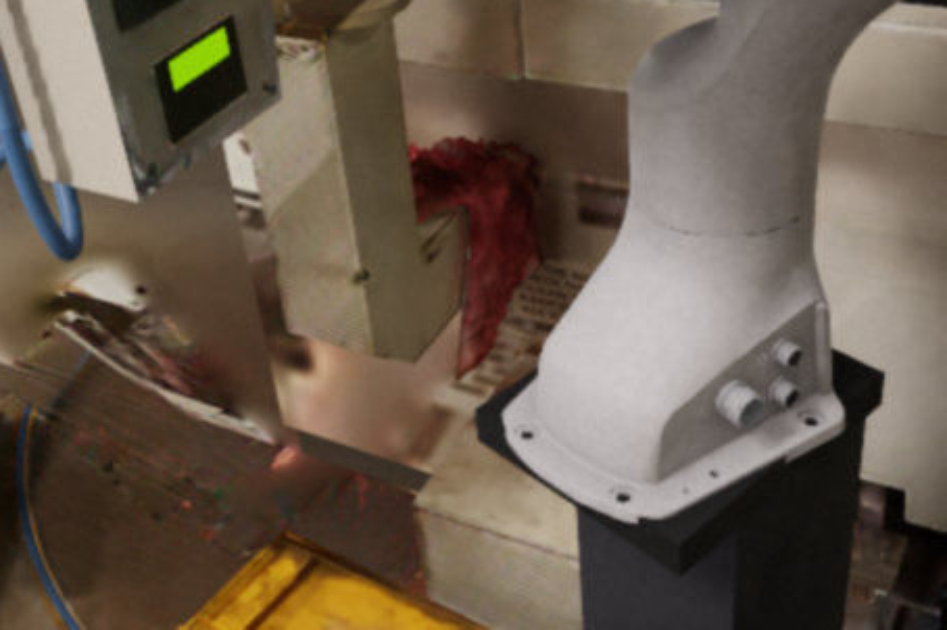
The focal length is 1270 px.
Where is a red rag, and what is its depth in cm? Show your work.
Position in the image: (495, 180)
Edges: (472, 141), (496, 337)
Size in the image = sqrt((496 - 472)^2 + (337 - 141)^2) = 197 px
Physical size ≈ 20.7 cm
Depth = focal length * physical size / size in the image = 1270 * 20.7 / 197 = 133.4 cm
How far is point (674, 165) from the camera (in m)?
0.72
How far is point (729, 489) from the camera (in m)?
0.75
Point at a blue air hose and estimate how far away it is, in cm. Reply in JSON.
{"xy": [7, 119], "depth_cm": 68.9}
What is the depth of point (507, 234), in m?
1.33
